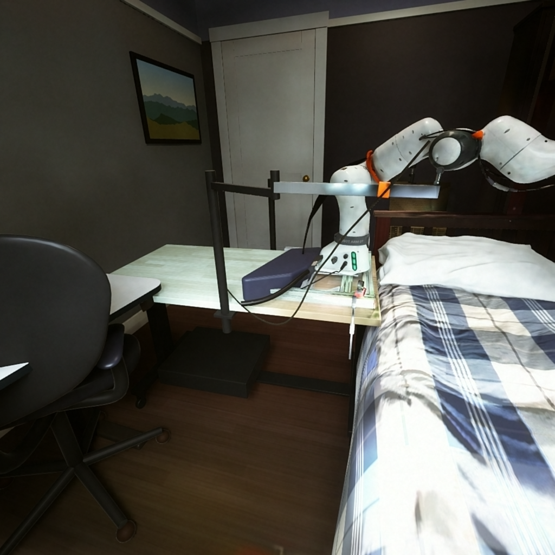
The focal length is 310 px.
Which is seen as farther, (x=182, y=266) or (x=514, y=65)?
(x=514, y=65)

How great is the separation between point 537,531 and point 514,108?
2.441m

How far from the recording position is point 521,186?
1331 millimetres

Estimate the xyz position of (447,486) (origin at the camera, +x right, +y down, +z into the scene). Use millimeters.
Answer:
(281, 344, 504)

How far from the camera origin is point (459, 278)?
1156mm

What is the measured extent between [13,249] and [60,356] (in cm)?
28.4

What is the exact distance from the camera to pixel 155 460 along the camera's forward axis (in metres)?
1.275

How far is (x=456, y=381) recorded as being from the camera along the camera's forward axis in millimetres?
734

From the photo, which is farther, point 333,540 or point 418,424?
point 333,540

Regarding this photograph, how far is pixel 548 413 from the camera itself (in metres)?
0.635

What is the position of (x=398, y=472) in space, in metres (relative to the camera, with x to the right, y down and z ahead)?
(0.221, 0.357, 0.559)

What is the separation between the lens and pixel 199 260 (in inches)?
59.46

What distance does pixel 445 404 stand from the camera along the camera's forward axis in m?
0.656

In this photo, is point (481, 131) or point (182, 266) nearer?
point (481, 131)

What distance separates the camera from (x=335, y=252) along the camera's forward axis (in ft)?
3.884

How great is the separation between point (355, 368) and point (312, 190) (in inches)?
37.39

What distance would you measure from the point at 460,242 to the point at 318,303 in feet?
2.400
